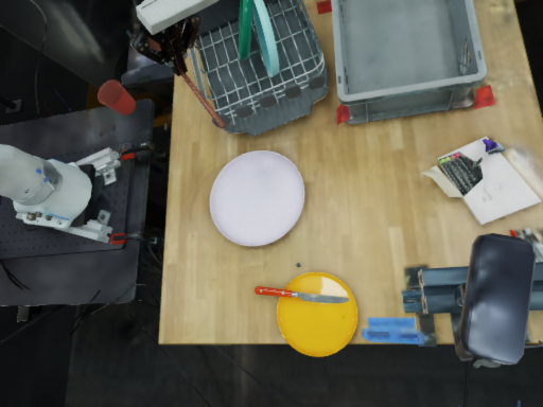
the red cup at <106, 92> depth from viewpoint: 1106 millimeters
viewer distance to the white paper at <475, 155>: 823 millimeters
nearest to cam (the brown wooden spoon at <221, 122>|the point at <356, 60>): The brown wooden spoon at <221, 122>
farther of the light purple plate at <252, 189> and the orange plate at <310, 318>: The light purple plate
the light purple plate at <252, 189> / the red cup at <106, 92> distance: 538 millimeters
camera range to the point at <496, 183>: 796 millimeters
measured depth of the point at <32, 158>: 877 millimeters
